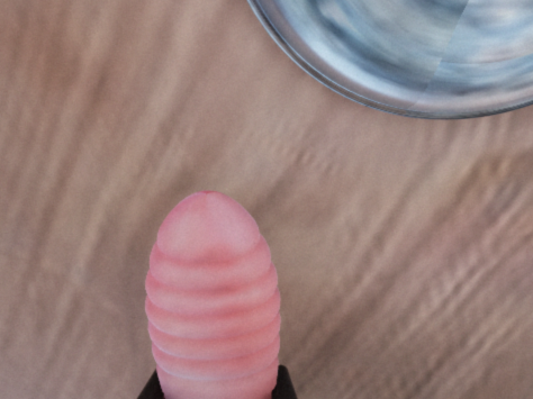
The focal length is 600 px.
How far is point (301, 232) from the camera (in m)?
0.146
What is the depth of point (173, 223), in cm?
9.1
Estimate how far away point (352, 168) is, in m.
0.136
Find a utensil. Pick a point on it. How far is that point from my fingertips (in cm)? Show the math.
Where the fingertips would meet: at (227, 390), depth ≈ 11.9 cm
Utensil: at (225, 329), depth ≈ 9.5 cm
Forward = object depth - fingertip depth = 9.5 - 11.9 = -2.4 cm
Right of the fingertips ≈ 0.2 cm
Down from the fingertips ≈ -1.8 cm
Distance = sqrt(forward^2 + right^2 + down^2) = sqrt((-2.4)^2 + 0.2^2 + (-1.8)^2) = 3.0 cm
